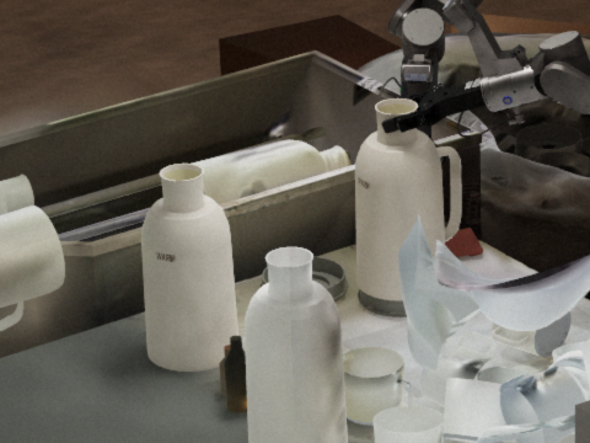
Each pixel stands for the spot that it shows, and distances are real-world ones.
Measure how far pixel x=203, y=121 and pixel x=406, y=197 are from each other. roughly 0.77m
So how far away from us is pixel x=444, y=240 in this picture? roughly 3.76m
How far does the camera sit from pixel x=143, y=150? roughly 4.31m
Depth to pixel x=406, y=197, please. roughly 3.67m
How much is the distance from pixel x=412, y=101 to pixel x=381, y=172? roughly 0.12m
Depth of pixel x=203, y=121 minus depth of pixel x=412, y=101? roughly 0.66m
